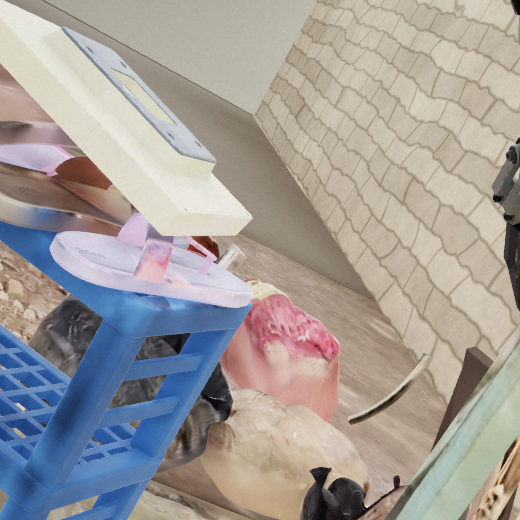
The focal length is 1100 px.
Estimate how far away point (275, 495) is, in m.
1.270
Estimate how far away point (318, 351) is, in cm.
131.4
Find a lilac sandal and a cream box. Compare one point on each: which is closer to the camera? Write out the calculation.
Lilac sandal: at (183, 273), depth ≈ 76.8 cm
Cream box: at (110, 135), depth ≈ 68.6 cm
Comparison: 68.6 < 76.8
Answer: cream box
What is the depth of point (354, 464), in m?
1.350
